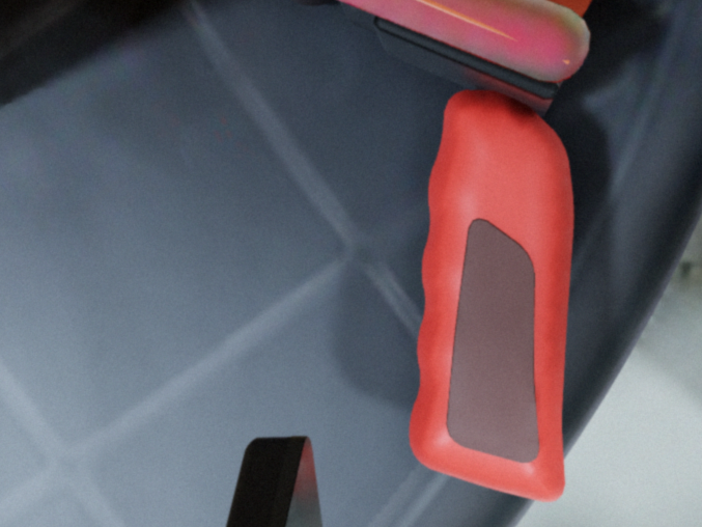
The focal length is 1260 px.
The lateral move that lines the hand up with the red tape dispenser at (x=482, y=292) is 18 mm to the left.
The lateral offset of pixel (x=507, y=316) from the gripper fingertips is 12 mm to the left.
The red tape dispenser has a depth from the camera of 306 mm.
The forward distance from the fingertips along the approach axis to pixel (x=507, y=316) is 133 mm.
